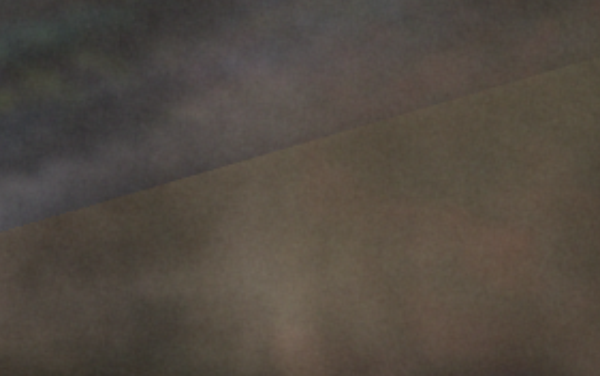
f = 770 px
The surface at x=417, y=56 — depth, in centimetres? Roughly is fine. It's 14 cm away.
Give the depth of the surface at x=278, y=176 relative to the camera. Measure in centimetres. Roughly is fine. It's 13 cm away.
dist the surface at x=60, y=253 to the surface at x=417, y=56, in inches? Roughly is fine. My estimate is 3 in.
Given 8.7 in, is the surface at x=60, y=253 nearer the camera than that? Yep.
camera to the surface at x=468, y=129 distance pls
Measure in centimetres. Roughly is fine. About 13 cm from the camera.
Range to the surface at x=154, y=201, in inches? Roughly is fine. It's 5 in away.
